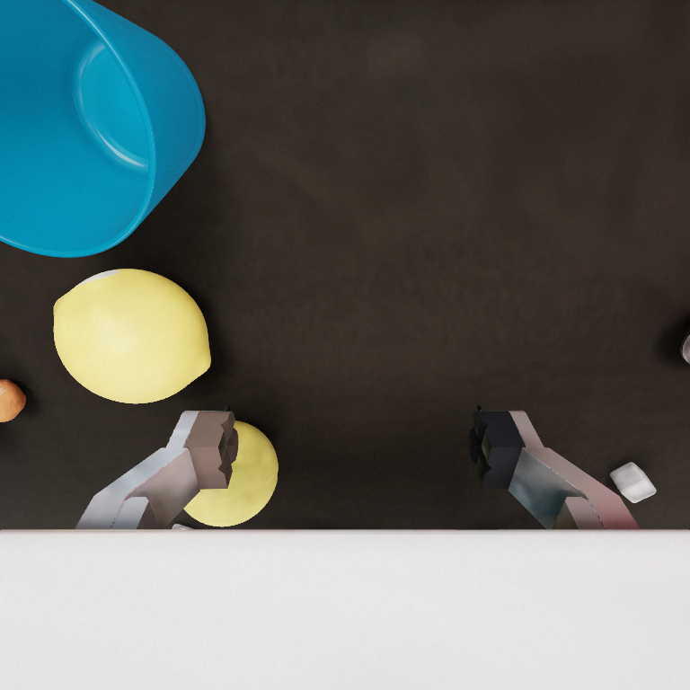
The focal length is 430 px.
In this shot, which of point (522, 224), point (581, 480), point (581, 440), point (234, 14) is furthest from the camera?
point (581, 440)

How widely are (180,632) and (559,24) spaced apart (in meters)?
0.234

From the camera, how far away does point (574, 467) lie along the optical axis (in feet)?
0.361

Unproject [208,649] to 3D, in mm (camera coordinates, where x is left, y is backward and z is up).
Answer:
(22, -68, -49)

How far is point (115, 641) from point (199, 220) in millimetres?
191

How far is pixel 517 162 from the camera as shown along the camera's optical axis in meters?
0.200

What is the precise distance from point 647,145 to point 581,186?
0.030m

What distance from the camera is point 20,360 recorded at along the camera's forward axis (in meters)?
0.272

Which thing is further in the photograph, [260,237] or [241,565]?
[260,237]

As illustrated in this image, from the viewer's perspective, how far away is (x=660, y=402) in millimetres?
274

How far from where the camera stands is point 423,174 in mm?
204

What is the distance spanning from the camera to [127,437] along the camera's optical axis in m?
0.307

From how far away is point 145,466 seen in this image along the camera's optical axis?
11.0cm

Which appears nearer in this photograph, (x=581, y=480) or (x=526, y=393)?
(x=581, y=480)

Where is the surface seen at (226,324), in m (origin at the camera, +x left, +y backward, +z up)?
(0.070, -0.253, 0.012)

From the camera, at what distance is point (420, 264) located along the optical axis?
0.751ft

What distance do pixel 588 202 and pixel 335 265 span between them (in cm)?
12.9
